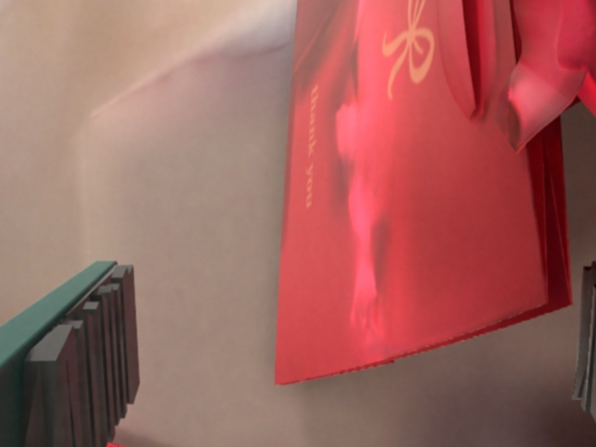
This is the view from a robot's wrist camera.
the surface at 324,186 / the surface at 541,171 distance (centimeters): 11.2
the surface at 324,186 vs the surface at 23,418 farther: surface at 324,186
depth reading for the surface at 389,85 (centimeters): 18.2
the surface at 389,85 ↔ the surface at 493,142 distance (centimeters): 6.1
the surface at 489,288 distance from the surface at 23,418 (centimeters): 7.5
range to the surface at 477,0 (centimeters): 13.3
camera-to-surface at 541,171 distance (centimeters): 11.4
distance camera to the surface at 489,288 (centimeters): 12.7
